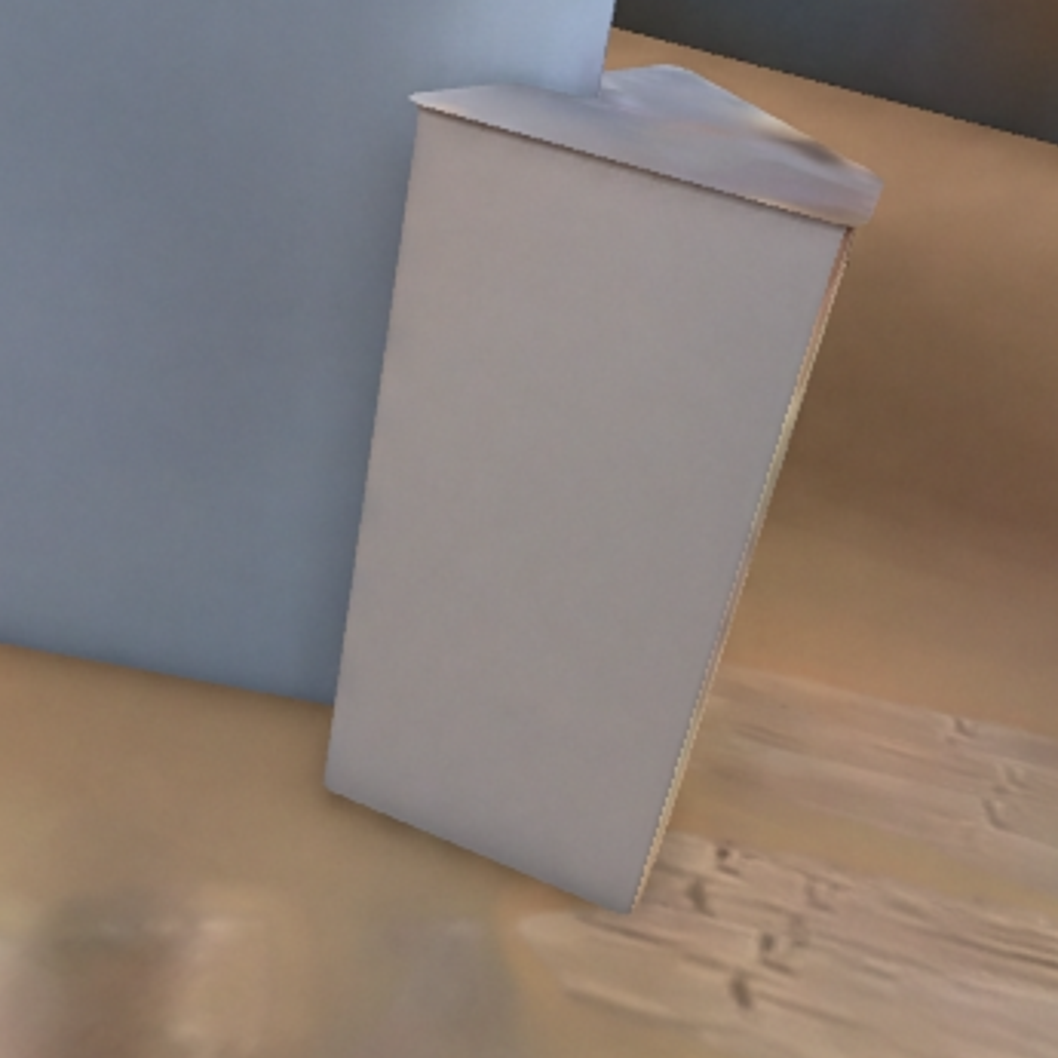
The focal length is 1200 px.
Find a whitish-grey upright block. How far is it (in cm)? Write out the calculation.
Pixel: (470, 703)
Edge pixels: (415, 827), (672, 68)
Apparent size = √((672 − 415)² + (827 − 68)²) = 801 px
Physical size ≈ 30.7 cm
Depth = focal length × physical size / apparent size = 1200 × 30.7 / 801 = 46.0 cm
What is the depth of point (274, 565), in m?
0.50
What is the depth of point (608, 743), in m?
0.42
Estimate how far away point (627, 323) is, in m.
0.36
